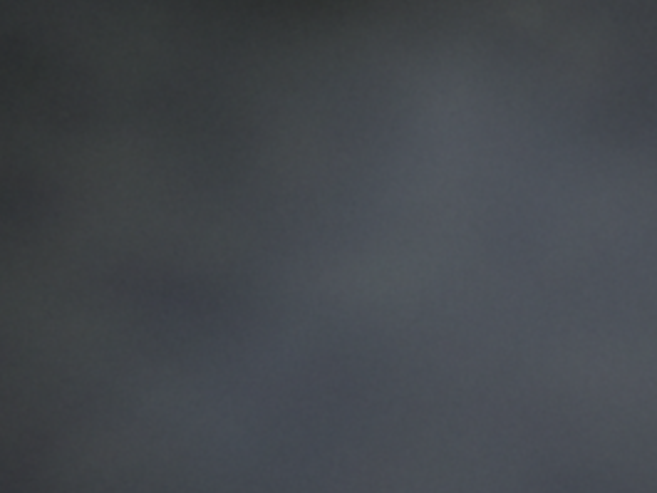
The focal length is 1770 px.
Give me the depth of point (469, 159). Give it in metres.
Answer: Approx. 0.328 m
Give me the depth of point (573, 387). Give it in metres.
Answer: Approx. 0.298 m
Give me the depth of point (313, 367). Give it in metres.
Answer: Approx. 0.301 m
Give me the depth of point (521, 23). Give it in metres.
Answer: Approx. 0.348 m
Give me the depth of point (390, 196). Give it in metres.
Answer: Approx. 0.323 m
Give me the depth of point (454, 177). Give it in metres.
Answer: Approx. 0.325 m
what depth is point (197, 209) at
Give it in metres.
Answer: Approx. 0.322 m
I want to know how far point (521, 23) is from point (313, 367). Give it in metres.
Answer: Approx. 0.090 m
